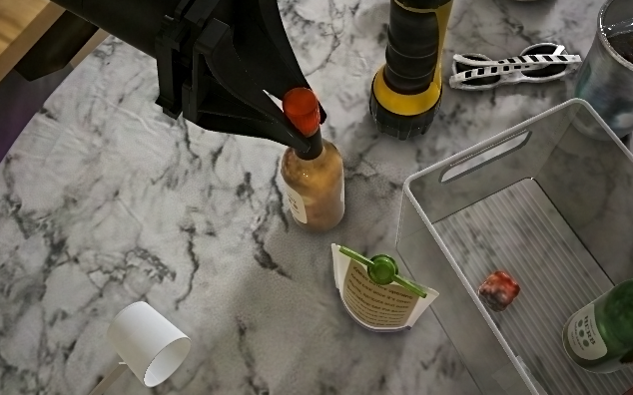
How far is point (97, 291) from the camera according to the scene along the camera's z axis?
51.8cm

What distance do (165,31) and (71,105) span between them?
0.346 meters

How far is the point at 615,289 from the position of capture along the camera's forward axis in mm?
395

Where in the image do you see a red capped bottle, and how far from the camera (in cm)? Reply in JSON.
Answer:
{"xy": [323, 168], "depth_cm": 43.7}

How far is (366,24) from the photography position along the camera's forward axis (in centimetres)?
62.7

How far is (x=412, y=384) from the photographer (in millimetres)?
474

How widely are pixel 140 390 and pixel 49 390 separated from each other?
0.256ft

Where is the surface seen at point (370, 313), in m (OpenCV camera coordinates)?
(0.042, 0.090, 0.453)

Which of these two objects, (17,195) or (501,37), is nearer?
(17,195)

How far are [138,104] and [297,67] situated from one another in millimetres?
282

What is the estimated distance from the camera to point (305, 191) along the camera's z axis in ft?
1.465

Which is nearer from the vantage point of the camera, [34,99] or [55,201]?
[55,201]

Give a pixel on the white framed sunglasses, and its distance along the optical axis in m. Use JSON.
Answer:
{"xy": [470, 76], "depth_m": 0.570}

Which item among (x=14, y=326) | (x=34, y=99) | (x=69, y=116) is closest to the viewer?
(x=14, y=326)

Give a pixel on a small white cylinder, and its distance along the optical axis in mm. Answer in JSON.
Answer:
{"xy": [155, 351], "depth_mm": 447}

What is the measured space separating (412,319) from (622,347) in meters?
0.145

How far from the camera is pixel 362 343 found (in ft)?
1.603

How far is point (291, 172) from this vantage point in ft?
1.450

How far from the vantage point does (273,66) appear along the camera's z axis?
379mm

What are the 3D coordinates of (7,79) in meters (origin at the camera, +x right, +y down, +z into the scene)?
(-0.416, -0.159, 0.773)
